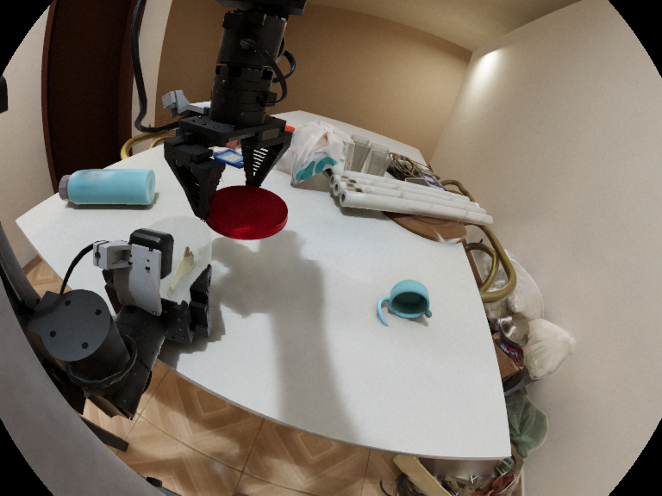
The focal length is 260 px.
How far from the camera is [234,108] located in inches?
7.62

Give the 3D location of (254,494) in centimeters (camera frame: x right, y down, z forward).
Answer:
(-25.6, 82.9, 54.7)

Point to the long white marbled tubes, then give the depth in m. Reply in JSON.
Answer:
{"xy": [428, 208], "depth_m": 0.654}

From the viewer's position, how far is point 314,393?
25.7 centimetres

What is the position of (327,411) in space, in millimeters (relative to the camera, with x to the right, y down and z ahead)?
(-4, 180, 243)

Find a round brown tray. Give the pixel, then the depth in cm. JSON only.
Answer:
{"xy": [440, 232], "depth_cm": 63.5}

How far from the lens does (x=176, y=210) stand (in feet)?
1.465

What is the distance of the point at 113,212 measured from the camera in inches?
15.11

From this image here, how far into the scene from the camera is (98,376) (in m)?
0.102

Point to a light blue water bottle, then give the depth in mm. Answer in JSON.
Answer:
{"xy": [102, 182], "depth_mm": 349}

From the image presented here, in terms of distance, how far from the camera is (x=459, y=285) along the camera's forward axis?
504mm

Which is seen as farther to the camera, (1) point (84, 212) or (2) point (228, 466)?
(2) point (228, 466)

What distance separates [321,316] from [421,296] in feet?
0.535

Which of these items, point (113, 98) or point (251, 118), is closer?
point (251, 118)

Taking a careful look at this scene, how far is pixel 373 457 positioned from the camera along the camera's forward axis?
755 millimetres

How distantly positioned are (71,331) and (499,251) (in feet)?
3.190

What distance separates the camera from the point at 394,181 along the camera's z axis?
724 millimetres

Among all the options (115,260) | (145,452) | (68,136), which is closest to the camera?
(115,260)

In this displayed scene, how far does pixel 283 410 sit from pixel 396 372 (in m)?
0.155

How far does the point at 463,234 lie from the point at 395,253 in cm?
29.1
